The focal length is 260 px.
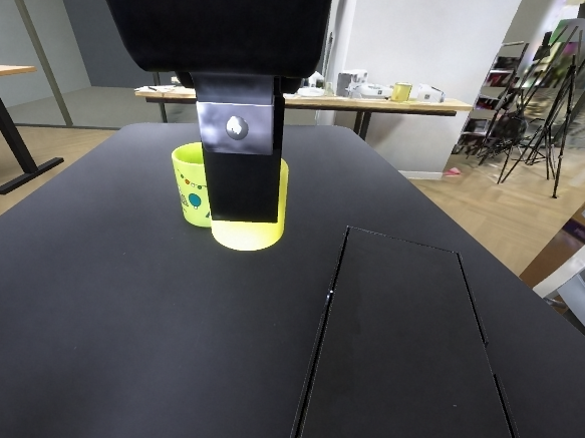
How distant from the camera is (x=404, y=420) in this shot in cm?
12.8

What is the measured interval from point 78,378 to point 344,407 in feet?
0.67

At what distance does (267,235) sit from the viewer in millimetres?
96

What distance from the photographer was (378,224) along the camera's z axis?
0.40 metres

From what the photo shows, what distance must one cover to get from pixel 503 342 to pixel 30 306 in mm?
456

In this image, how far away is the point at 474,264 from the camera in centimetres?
34.6

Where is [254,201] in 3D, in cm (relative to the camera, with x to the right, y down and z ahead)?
(-1.2, -0.5, 7.7)

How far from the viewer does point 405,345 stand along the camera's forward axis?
0.16 m

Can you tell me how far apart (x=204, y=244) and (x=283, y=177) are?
0.883ft

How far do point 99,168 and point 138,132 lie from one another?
242 mm

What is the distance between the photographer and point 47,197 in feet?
1.25

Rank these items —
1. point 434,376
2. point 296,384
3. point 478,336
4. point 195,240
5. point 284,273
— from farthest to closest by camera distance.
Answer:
1. point 195,240
2. point 284,273
3. point 296,384
4. point 478,336
5. point 434,376

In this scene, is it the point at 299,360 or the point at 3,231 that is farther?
the point at 3,231

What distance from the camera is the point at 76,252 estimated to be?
292 millimetres

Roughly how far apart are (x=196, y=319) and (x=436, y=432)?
0.20 metres

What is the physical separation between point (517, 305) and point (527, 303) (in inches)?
0.54

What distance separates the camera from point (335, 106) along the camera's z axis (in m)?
1.53

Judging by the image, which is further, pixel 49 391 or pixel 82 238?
pixel 82 238

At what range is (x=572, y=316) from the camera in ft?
2.28

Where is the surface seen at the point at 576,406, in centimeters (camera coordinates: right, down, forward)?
(21.6, 14.5, 21.7)

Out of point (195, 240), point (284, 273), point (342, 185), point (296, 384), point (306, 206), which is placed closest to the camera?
point (296, 384)

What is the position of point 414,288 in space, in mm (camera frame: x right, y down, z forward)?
(89, 52, 200)

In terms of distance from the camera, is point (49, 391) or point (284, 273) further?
point (284, 273)
